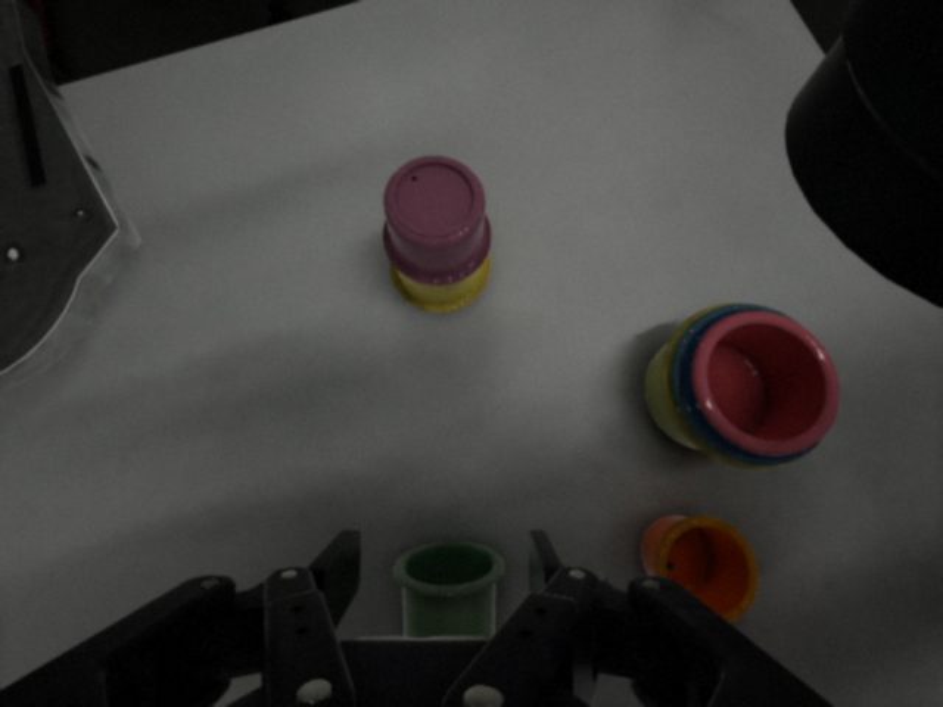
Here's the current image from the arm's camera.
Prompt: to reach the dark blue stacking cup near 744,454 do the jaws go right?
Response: yes

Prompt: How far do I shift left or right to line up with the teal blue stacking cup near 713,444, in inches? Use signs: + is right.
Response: 5.0

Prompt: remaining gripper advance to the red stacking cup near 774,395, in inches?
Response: 2.3

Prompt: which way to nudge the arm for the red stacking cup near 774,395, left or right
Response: right

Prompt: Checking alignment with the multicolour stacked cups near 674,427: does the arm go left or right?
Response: right

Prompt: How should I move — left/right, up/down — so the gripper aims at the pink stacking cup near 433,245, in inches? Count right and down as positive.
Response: [-0.3, -5.1]

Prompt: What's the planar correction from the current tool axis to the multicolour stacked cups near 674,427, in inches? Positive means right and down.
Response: [4.9, -1.6]

